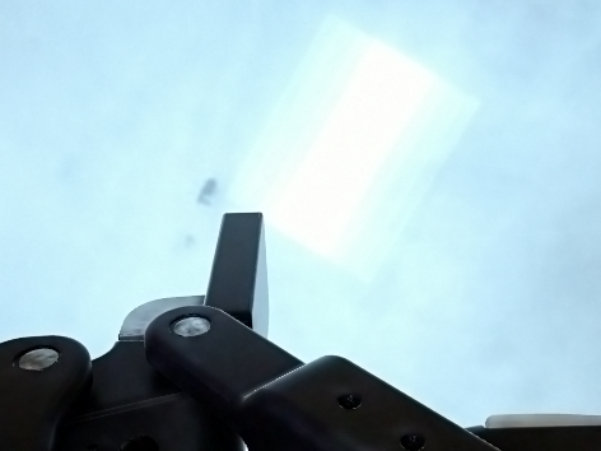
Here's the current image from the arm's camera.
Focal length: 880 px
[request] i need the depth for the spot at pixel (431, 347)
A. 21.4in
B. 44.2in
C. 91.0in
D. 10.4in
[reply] D
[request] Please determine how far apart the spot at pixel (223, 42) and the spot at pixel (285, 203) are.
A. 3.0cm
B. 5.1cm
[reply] B
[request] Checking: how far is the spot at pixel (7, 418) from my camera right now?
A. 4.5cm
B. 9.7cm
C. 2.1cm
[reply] B
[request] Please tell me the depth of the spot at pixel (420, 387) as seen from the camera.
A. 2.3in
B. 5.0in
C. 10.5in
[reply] C
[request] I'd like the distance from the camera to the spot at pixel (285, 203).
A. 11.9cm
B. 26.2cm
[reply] B
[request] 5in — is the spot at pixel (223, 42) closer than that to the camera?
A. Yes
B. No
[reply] B
